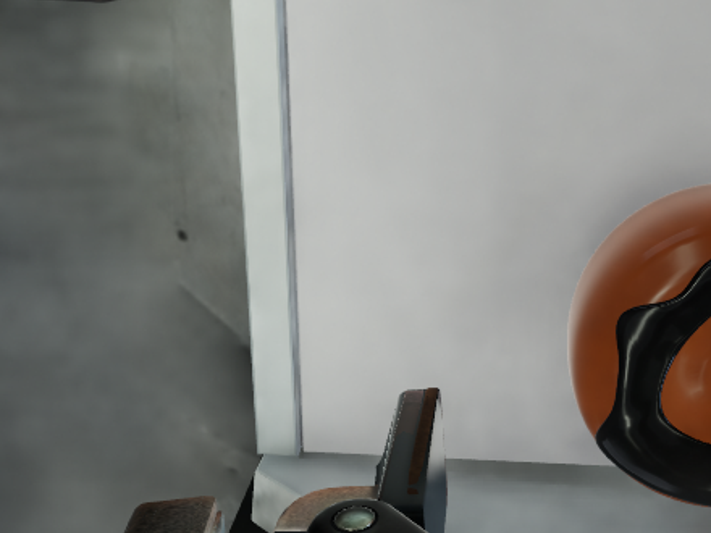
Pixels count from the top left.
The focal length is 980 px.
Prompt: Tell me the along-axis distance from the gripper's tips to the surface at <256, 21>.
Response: About 1.0 in

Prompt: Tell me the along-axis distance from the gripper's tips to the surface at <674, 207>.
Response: About 0.5 in

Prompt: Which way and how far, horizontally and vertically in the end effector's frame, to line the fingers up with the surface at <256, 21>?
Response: 3.1 in to the left / 2.4 in up

